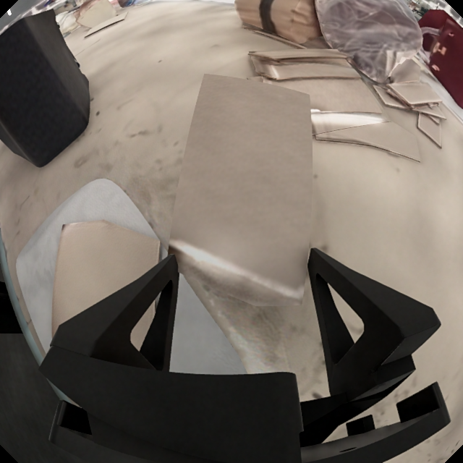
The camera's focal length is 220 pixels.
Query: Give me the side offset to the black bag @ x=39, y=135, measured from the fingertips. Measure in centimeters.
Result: Left by 29.6 centimeters
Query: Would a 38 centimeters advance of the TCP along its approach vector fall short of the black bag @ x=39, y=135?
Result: Nope
